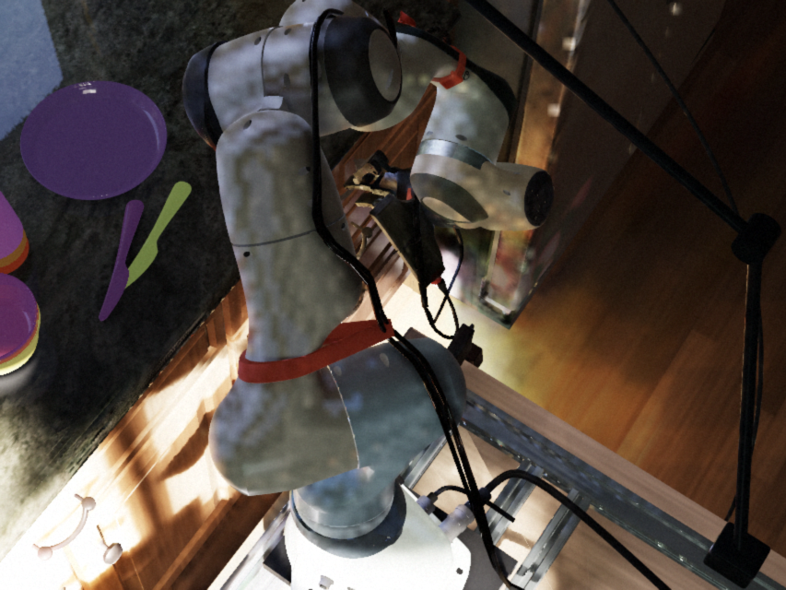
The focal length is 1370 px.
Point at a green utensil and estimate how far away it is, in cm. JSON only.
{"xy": [147, 250], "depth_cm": 172.3}
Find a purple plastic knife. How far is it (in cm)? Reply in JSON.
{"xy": [133, 218], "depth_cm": 173.6}
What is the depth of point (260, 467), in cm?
127.5
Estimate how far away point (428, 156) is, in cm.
165.4
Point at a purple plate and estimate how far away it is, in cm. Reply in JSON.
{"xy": [56, 145], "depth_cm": 179.0}
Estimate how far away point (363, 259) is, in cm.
228.9
